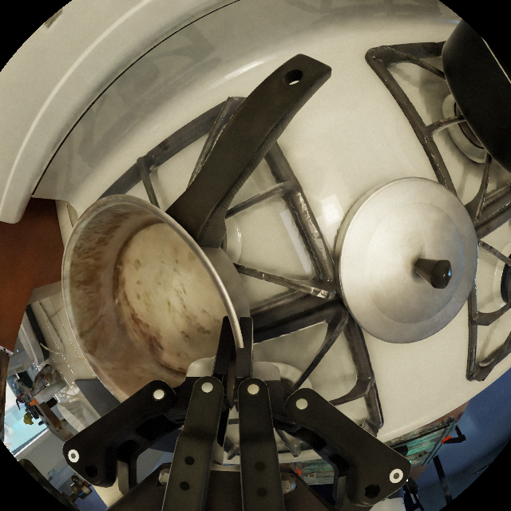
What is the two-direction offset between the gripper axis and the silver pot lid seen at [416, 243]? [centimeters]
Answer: 14.5 cm to the right, 2.7 cm up
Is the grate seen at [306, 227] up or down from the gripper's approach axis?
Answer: up
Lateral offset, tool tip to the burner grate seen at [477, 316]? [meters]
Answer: 0.276 m to the right
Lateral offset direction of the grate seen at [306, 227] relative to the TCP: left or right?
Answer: right
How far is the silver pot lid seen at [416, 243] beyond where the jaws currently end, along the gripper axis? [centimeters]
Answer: around 5.2 cm
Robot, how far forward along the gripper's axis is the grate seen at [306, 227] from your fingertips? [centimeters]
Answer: around 9.4 cm
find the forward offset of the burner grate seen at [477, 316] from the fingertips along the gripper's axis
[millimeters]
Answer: around 17 mm
